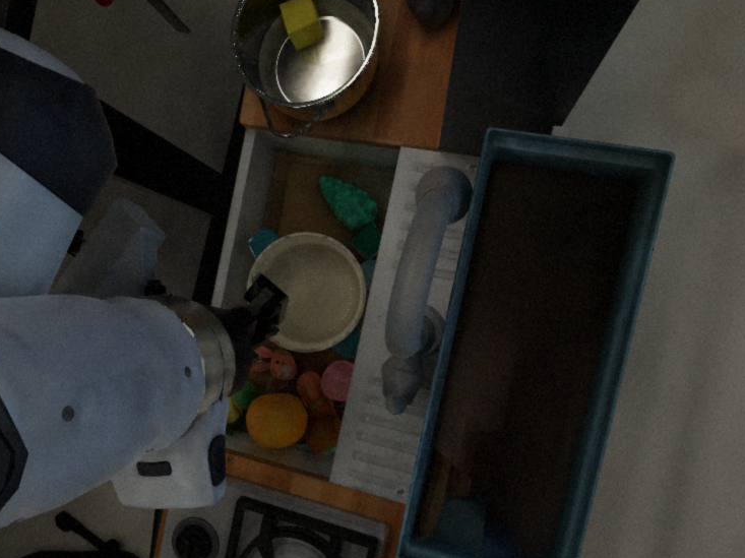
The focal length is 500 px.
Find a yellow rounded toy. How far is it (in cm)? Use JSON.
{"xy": [265, 414], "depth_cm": 51.5}
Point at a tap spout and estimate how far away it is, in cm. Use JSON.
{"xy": [441, 198], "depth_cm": 26.3}
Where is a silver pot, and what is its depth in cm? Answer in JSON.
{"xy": [337, 81], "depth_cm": 47.1}
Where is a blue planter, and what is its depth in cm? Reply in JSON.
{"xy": [539, 370], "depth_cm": 30.2}
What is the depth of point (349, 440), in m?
0.475
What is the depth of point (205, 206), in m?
0.939
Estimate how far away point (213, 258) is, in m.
1.079
